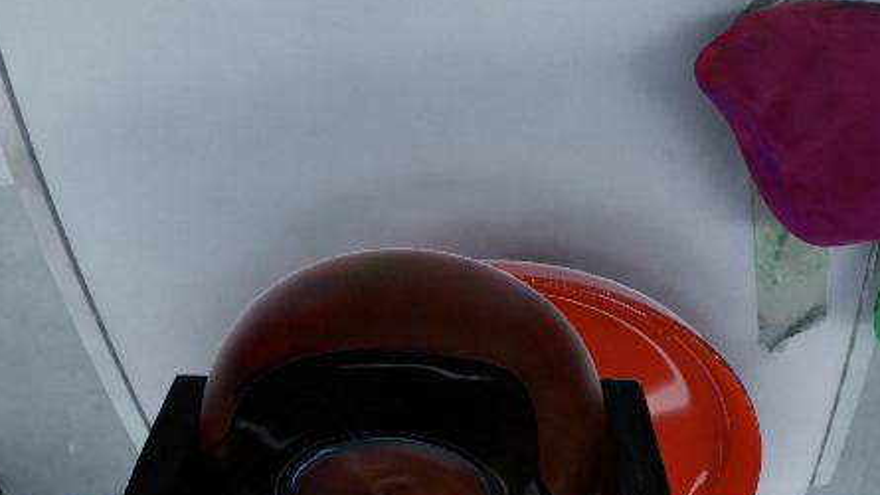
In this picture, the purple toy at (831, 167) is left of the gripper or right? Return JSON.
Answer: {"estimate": "right"}
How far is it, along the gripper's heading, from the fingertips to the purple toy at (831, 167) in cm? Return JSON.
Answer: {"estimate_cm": 4.5}
